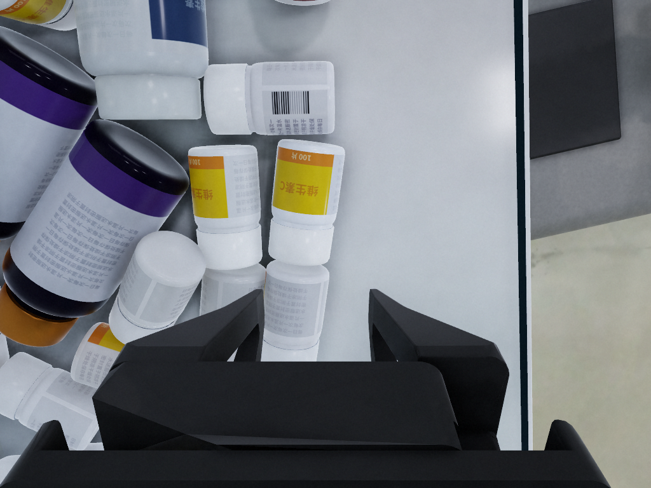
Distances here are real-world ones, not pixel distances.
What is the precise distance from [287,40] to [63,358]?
200 mm

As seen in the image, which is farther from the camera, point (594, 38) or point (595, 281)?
point (595, 281)

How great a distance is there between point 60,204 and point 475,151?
184mm

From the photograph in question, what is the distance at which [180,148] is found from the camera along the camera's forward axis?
0.757 ft

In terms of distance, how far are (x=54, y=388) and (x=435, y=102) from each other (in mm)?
230

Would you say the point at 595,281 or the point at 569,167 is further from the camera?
the point at 595,281

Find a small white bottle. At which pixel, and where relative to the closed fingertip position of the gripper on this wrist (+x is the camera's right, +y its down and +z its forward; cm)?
(168, 293), offset (-6.2, -0.2, 1.9)

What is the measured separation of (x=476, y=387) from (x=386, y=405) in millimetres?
27

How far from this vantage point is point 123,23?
17.1cm

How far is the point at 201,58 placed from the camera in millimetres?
192

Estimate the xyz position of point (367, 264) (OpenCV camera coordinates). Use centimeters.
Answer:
(2.2, 1.1, 24.7)

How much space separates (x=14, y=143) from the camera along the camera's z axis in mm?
188

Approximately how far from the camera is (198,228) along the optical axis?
22.0cm

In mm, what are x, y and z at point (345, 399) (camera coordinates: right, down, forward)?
(4, 30, 94)

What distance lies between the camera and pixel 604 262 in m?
0.980

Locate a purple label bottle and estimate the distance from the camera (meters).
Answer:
[74,223], 0.192 meters

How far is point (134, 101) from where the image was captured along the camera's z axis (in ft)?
0.598

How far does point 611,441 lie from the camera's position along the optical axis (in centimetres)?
108.9

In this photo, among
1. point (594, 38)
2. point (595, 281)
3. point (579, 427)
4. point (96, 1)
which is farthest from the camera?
point (579, 427)
